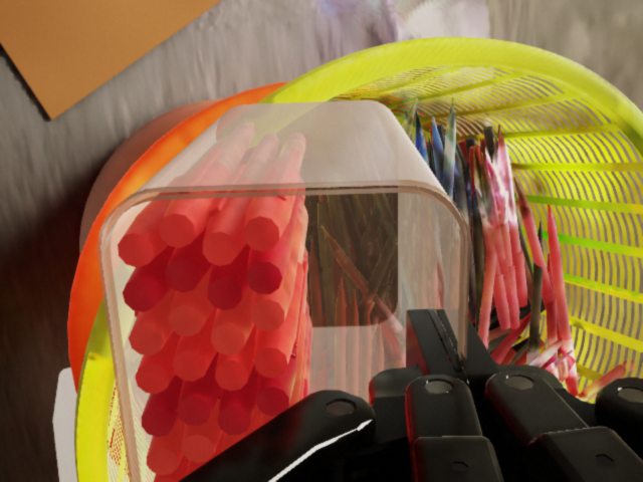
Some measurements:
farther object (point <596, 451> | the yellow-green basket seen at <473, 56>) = the yellow-green basket seen at <473, 56>
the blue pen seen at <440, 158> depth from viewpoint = 47.3cm
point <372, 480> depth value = 11.7cm
